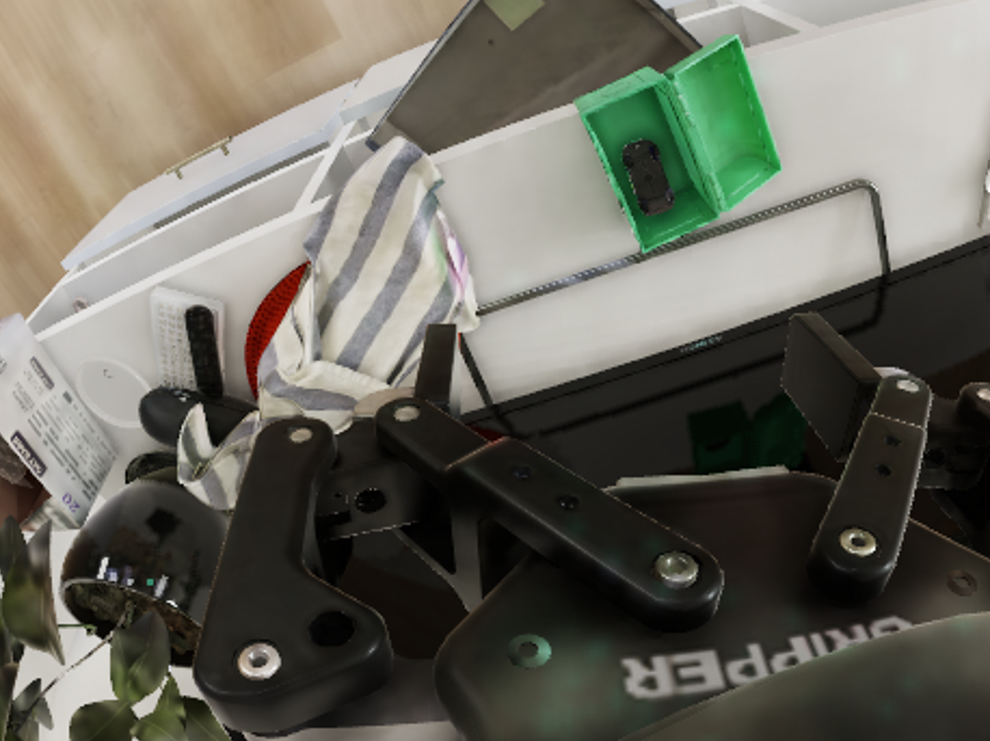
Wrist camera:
(1) How distant is the toy car at (638, 152) from the gripper fingertips? Answer in a sentence.
Solution: From the fingertips, the distance to the toy car at (638, 152) comes to 0.414 m.
(2) Is the gripper currently to the right of the green storage box at (720, 139), so that it must move left?
Solution: No.
(3) How far forward, along the gripper's axis, is the green storage box at (720, 139) from the tips of the jaws? Answer in a sentence.
Solution: The along-axis distance from the fingertips to the green storage box at (720, 139) works out to 0.412 m.
(4) Is the point at (450, 312) further left than the gripper is?
Solution: Yes.
(5) Can you confirm the point at (357, 383) lies to the right of the end effector?
Solution: No.
(6) Left of the end effector or right of it, where's the point at (457, 158)? Answer in a sentence.
Solution: Horizontally, the point at (457, 158) is offset from the gripper to the left.
(7) Please estimate how far the point at (450, 312) lies ahead of the gripper tips along its pointing axis. Answer in a sentence.
Solution: The point at (450, 312) lies ahead of the gripper tips, along the gripper axis, by 0.384 m.
